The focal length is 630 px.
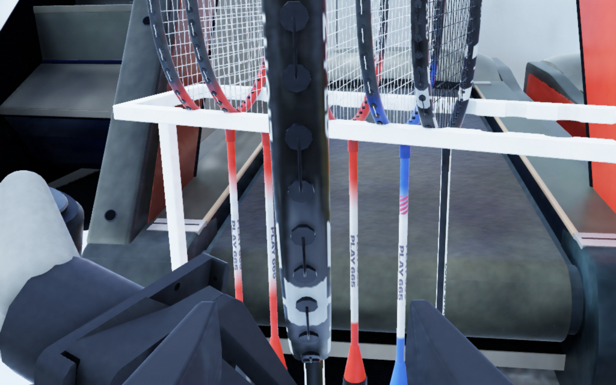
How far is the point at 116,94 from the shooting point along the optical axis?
1.084m

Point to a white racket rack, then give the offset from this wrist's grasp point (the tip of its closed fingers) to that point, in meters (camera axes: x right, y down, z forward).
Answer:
[465, 142], offset (0.103, -0.057, 0.305)

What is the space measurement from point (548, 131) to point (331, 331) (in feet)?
2.804

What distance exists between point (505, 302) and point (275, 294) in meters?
0.466

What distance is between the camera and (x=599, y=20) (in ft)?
3.877

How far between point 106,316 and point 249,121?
0.869 feet

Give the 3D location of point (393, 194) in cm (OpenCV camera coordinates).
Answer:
(16.9, 0.4, 125.9)

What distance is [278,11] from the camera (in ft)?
0.327

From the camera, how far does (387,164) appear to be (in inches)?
57.29

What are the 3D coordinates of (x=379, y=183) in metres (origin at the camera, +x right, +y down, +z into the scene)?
(0.149, -0.020, 1.328)

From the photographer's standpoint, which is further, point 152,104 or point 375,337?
point 375,337

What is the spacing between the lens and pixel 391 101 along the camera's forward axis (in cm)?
55.5

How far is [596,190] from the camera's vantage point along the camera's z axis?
1.172 metres

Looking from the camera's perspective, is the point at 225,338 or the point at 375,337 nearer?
the point at 225,338

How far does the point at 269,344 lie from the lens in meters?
0.257

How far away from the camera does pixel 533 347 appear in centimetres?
104.0

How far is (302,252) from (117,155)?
3.196 ft

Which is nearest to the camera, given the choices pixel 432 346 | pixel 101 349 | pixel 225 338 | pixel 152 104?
pixel 432 346
